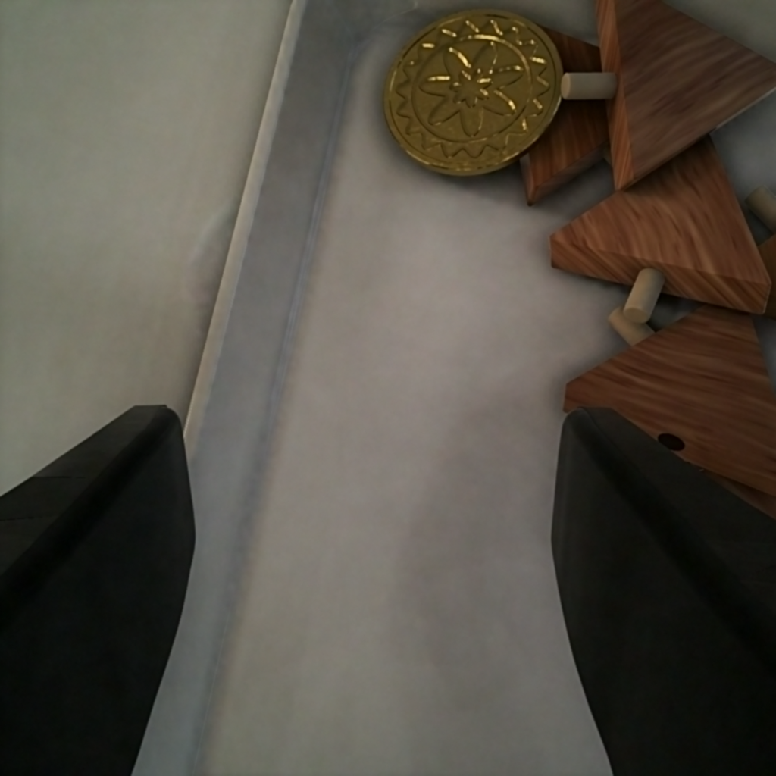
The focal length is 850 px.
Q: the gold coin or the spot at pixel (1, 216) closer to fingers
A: The gold coin is closer.
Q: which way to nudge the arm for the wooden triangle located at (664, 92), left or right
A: Right for the wooden triangle located at (664, 92).
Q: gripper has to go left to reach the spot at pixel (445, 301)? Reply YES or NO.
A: NO.
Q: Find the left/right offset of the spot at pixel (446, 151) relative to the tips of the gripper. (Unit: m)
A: 0.014 meters right to line up with the spot at pixel (446, 151).
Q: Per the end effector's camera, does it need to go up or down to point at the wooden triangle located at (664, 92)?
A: Up from the camera's view.
